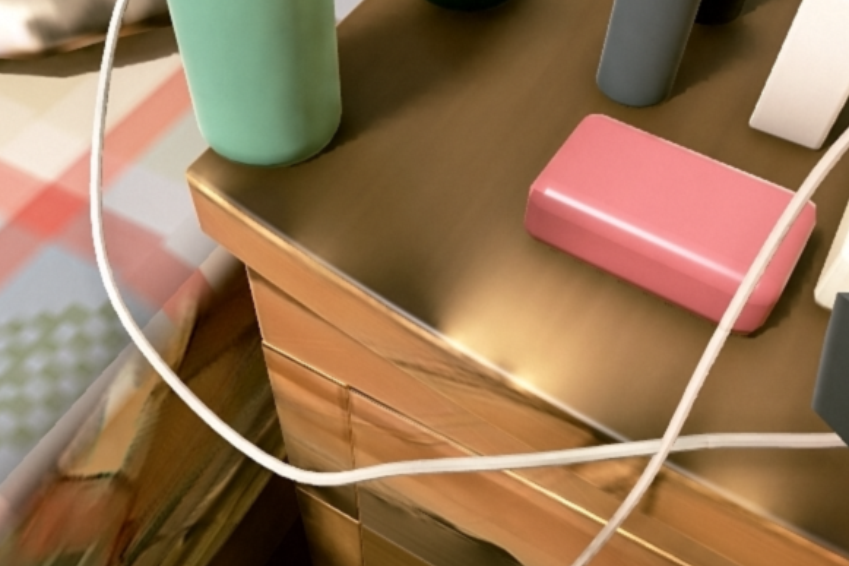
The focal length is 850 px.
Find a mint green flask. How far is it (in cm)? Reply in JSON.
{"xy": [259, 70], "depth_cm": 25.6}
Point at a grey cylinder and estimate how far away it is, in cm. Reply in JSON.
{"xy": [656, 37], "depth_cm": 28.3}
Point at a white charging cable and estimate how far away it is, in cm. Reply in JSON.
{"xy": [636, 448], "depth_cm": 22.2}
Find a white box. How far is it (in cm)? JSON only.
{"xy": [830, 37], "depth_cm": 26.3}
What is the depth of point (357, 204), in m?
0.281
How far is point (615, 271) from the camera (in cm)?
25.5
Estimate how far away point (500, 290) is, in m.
0.260
